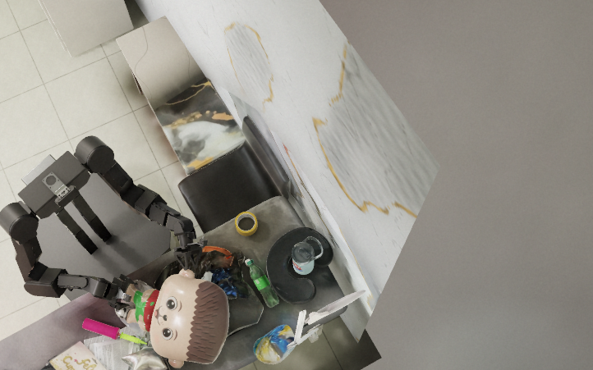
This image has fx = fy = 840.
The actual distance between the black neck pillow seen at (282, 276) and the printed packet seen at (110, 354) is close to 0.81 metres.
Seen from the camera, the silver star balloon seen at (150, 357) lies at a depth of 3.46 metres.
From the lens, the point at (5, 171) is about 4.78 metres away.
